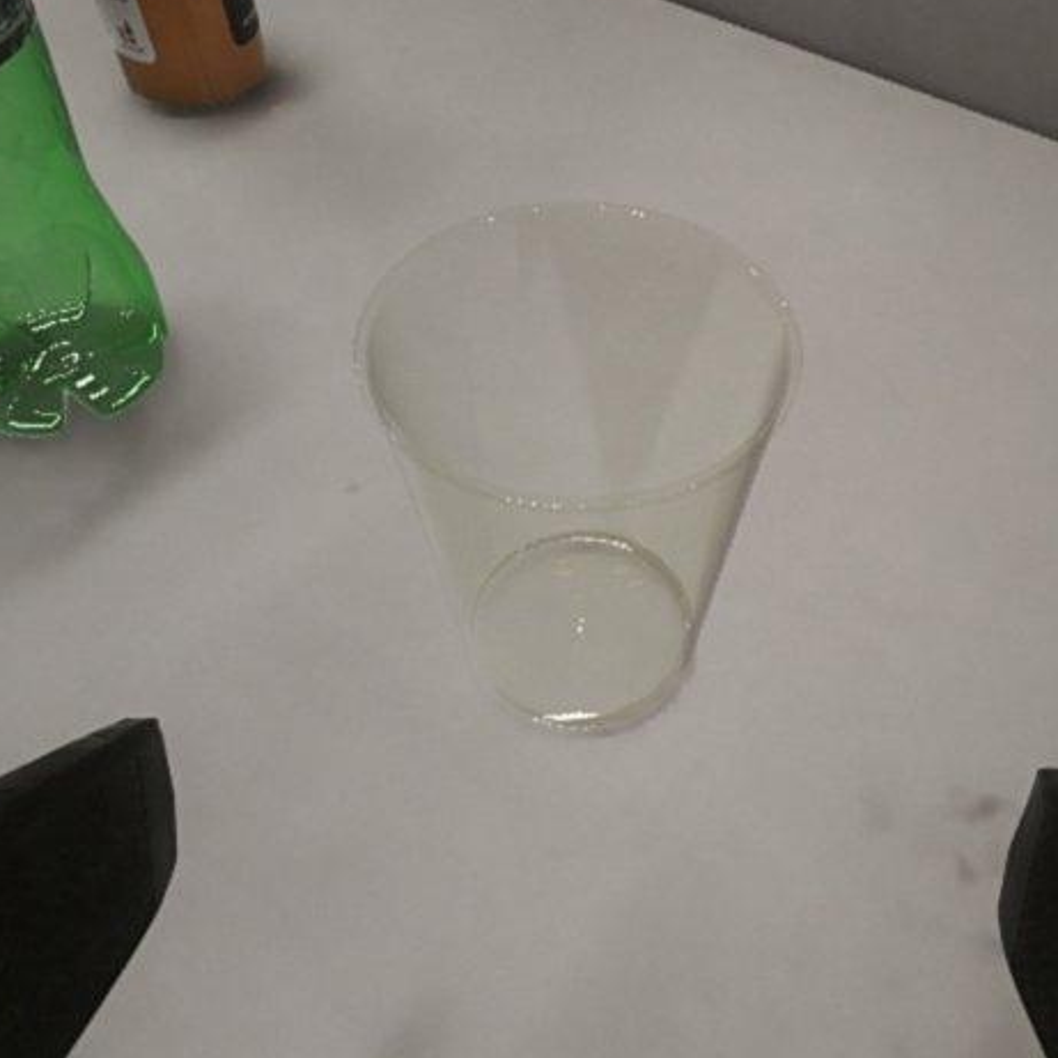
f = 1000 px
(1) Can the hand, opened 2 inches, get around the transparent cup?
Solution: no
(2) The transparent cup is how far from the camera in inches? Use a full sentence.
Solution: In this image, the depth of the transparent cup is roughly 9.1 inches.
